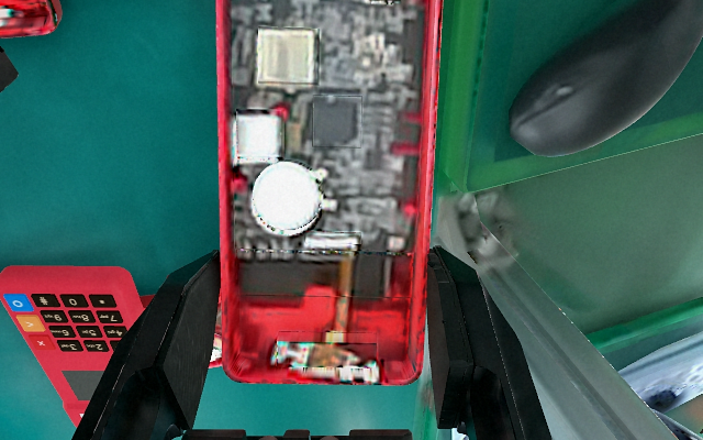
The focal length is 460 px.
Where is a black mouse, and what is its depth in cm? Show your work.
Position in the image: (649, 51)
Edges: (575, 33), (645, 113)
Size in the image = √((645 - 575)² + (113 - 33)²) = 106 px
Real size ≈ 5.1 cm
Distance from the camera = focal length · real size / size in the image = 460 · 5.1 / 106 = 22.1 cm
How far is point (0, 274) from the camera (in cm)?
22.3
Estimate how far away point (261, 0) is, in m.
0.13
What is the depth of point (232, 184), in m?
0.14
